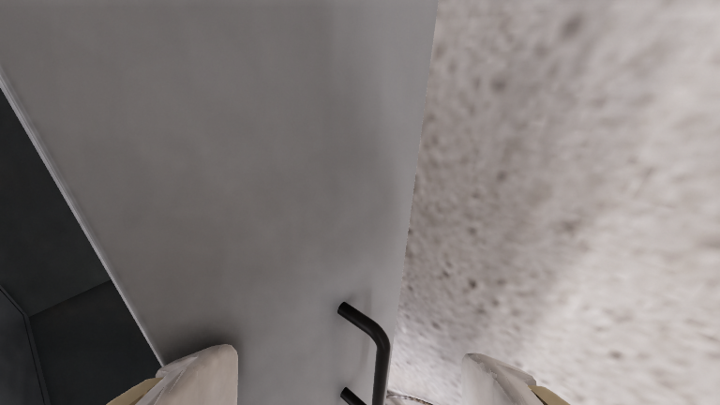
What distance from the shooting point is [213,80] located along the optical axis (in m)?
0.060

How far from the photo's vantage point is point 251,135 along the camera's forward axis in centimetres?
7.2

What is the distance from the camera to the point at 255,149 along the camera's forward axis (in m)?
0.074

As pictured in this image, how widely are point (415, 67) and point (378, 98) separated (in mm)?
33

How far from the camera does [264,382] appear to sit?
11.1 centimetres

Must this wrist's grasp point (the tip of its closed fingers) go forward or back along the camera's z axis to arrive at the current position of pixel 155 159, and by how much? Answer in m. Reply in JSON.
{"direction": "back", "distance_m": 0.033}

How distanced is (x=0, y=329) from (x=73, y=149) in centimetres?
55.5

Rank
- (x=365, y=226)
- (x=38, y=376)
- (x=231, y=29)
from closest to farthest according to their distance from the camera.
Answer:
(x=231, y=29), (x=365, y=226), (x=38, y=376)

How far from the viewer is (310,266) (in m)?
0.111

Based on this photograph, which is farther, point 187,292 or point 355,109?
point 355,109

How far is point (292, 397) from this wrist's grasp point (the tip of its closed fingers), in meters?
0.066

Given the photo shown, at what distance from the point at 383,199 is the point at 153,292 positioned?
10.5cm

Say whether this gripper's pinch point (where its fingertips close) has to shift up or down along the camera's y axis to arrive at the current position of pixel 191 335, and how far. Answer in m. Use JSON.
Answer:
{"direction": "up", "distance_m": 0.021}

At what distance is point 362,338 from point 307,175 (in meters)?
0.140

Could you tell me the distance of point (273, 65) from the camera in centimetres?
7.0

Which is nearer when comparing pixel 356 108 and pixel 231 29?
pixel 231 29

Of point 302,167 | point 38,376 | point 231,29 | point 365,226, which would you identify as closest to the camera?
point 231,29

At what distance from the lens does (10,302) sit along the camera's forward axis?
443mm

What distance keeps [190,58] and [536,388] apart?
0.359 ft

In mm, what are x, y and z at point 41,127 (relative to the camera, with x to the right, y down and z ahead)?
(-51, -12, 43)

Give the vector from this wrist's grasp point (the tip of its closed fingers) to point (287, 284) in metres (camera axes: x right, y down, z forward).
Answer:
(-0.025, -0.027, 0.014)

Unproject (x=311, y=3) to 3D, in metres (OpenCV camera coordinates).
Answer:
(-0.013, -0.055, 0.074)

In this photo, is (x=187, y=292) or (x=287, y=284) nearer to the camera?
(x=187, y=292)

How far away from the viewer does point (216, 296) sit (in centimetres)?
7.9

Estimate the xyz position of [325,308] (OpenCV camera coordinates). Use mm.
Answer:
(-17, 53, 132)

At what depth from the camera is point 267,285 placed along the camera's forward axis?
0.309 feet

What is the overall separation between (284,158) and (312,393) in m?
0.137
